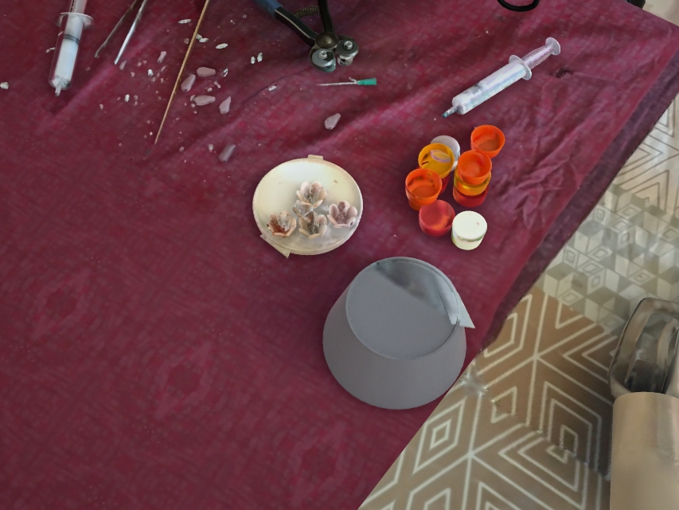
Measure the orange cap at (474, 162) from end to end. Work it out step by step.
Physical span ≈ 3.0 cm
Edges: (474, 149), (474, 184)
Apparent span = 184 − 149 = 35 px
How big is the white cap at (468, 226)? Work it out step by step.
Physical span ≈ 3.3 cm
Edges: (458, 247), (476, 212)
Apparent span = √((476 − 458)² + (247 − 212)²) = 39 px
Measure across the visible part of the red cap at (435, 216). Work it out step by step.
Physical span ≈ 3.2 cm
Edges: (429, 235), (441, 200)
Apparent span = √((441 − 429)² + (235 − 200)²) = 37 px
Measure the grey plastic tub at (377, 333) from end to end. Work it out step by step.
Physical span ≈ 12.0 cm
Edges: (353, 395), (446, 275)
Apparent span = √((446 − 353)² + (395 − 275)²) = 152 px
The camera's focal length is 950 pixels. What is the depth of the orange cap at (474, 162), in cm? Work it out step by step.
Distance from the camera = focal length × physical span ÷ apparent span = 950 × 3.0 ÷ 35 = 81.4 cm
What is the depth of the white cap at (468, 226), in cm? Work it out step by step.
Distance from the camera = focal length × physical span ÷ apparent span = 950 × 3.3 ÷ 39 = 80.4 cm
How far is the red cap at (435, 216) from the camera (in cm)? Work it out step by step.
Distance from the camera = focal length × physical span ÷ apparent span = 950 × 3.2 ÷ 37 = 82.2 cm
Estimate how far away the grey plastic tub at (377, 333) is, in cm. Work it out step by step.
Distance from the camera = focal length × physical span ÷ apparent span = 950 × 12.0 ÷ 152 = 75.0 cm
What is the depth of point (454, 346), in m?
0.727
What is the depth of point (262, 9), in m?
0.937
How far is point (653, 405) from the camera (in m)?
0.693
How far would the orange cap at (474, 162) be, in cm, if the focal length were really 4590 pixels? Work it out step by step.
Distance from the camera = focal length × physical span ÷ apparent span = 4590 × 3.0 ÷ 35 = 393.4 cm
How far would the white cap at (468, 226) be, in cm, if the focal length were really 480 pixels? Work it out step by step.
Distance from the camera = focal length × physical span ÷ apparent span = 480 × 3.3 ÷ 39 = 40.6 cm
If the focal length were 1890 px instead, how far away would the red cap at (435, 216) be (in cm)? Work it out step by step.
Distance from the camera = focal length × physical span ÷ apparent span = 1890 × 3.2 ÷ 37 = 163.5 cm
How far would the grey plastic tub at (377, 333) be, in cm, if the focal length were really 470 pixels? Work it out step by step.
Distance from the camera = focal length × physical span ÷ apparent span = 470 × 12.0 ÷ 152 = 37.1 cm
